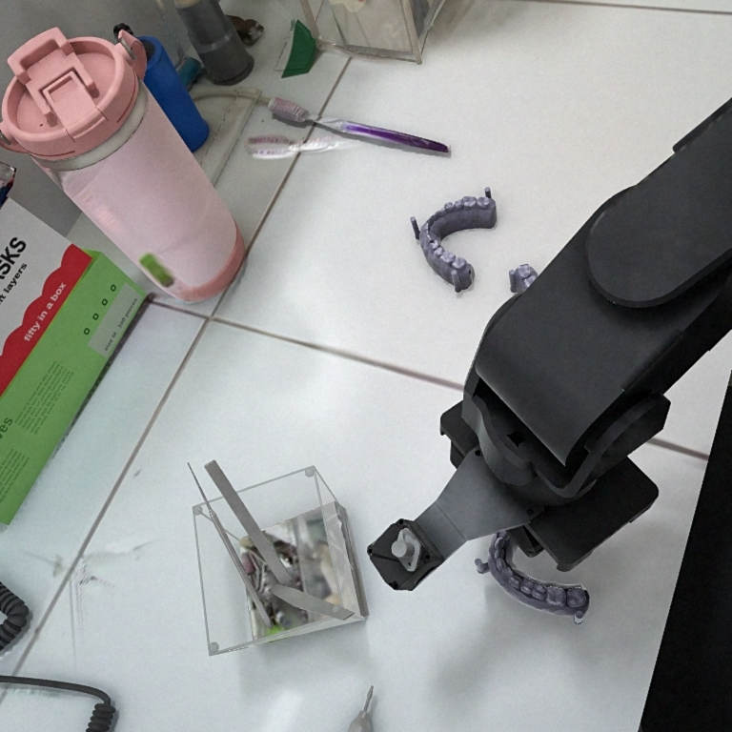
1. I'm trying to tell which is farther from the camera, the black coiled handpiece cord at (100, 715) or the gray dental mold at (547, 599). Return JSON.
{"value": "black coiled handpiece cord"}
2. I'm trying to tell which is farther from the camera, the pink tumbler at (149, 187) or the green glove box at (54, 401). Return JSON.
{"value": "green glove box"}
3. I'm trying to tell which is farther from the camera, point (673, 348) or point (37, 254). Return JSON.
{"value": "point (37, 254)"}
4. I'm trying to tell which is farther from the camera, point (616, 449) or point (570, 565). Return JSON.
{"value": "point (570, 565)"}
